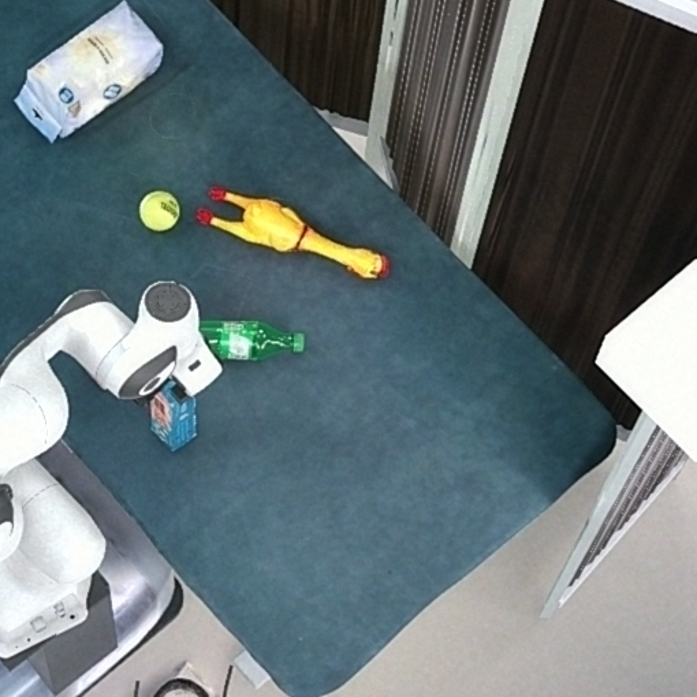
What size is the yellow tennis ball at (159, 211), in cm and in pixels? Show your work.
True size: about 6.8 cm
Endpoints: (159, 191), (159, 230)
Size in the image = 230 - 191 = 39 px
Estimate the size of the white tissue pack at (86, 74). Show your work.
True size: about 26.6 cm
Endpoints: (27, 118), (148, 29)
Size in the image = sqrt((148 - 27)^2 + (118 - 29)^2) = 150 px
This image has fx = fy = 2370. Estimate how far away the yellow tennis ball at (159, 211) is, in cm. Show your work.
Distance = focal length * true size / size in the image = 2370 * 6.8 / 39 = 413.2 cm
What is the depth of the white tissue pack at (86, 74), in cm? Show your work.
Distance = focal length * true size / size in the image = 2370 * 26.6 / 150 = 420.3 cm
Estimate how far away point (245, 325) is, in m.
3.96
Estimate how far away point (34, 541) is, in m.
3.47
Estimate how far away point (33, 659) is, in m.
4.08
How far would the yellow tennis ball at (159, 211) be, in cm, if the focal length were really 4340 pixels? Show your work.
Distance = focal length * true size / size in the image = 4340 * 6.8 / 39 = 756.7 cm
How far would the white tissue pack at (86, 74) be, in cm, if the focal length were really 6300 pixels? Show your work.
Distance = focal length * true size / size in the image = 6300 * 26.6 / 150 = 1117.2 cm
